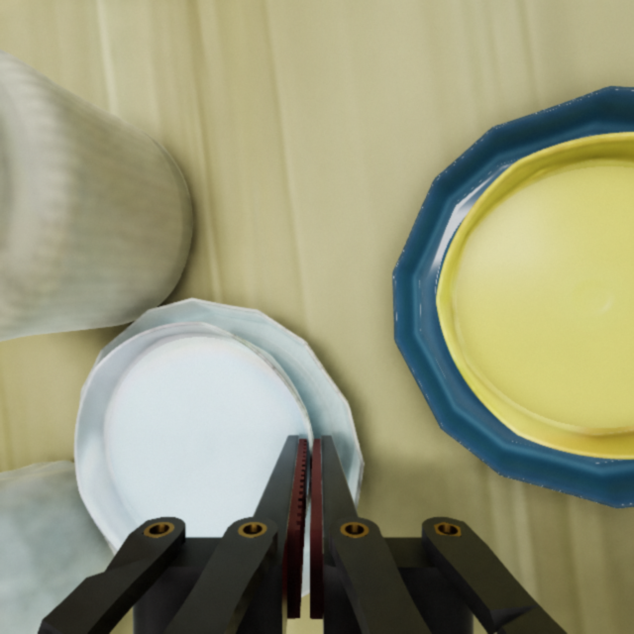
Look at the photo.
Q: Quick one: the surface at (235, 120) nearer the lens than the surface at (624, 500)? (yes/no)
A: No.
Q: Which of these is closer to the viewer: the surface at (603, 4) or the surface at (62, 37)?
A: surface at (603, 4)
Q: Estimate depth: the surface at (190, 486). Measure in millimeters. Leave out the unit.
A: 187
Q: How long would a straight line from the surface at (603, 4) to the surface at (253, 193) be? Measure in millimeters. Leave out the unit.
A: 153
Q: What distance separates the surface at (350, 80) from the camera? Measure in millimeters. Leave out the unit.
A: 183
Q: Please give distance of the surface at (235, 120) from the surface at (62, 37). Measure in millimeters. Leave out the unit.
A: 115
Q: Estimate the camera's range to the surface at (253, 193). Measure in millimeters. Leave out the unit.
A: 197
